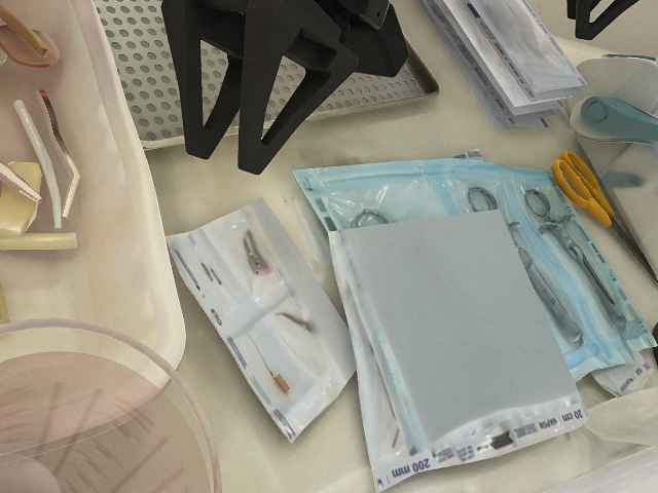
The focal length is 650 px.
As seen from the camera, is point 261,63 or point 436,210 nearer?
point 261,63

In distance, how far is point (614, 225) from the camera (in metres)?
0.62

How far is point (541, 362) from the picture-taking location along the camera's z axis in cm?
43.9

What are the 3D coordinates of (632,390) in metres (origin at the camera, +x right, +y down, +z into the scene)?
(0.233, 0.111, 0.498)

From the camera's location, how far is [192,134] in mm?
336

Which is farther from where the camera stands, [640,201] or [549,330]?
[640,201]

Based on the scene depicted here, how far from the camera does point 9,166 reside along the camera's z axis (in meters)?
0.32

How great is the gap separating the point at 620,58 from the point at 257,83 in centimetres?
47.7

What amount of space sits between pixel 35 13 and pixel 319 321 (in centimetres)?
23.6

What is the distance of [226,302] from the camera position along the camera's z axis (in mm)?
343

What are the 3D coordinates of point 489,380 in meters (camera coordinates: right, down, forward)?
(0.103, 0.086, 0.414)

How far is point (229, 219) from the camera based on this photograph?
0.38 meters

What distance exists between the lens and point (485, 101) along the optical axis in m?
0.62

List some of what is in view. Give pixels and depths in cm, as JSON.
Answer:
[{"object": "small white pouch", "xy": [233, 287], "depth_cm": 35.8}, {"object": "sterilization pouch", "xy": [458, 307], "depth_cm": 42.9}, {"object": "yellow scissors", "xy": [595, 198], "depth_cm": 62.5}]

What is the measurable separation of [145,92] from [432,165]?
217 millimetres

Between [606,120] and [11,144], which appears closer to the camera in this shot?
[11,144]

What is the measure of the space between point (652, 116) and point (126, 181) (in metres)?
0.51

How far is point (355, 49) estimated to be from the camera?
0.40 meters
